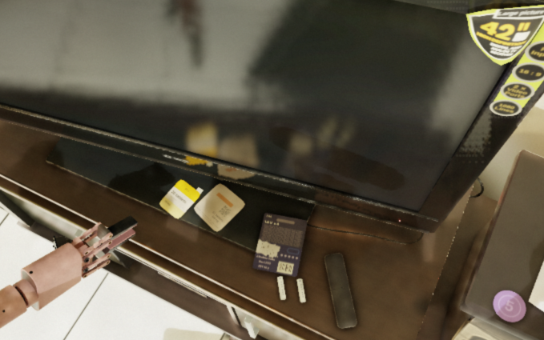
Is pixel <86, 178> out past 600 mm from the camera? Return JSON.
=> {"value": true}
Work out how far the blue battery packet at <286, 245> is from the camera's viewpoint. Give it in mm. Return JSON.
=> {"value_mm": 1068}
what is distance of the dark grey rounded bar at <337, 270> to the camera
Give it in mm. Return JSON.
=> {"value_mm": 1047}
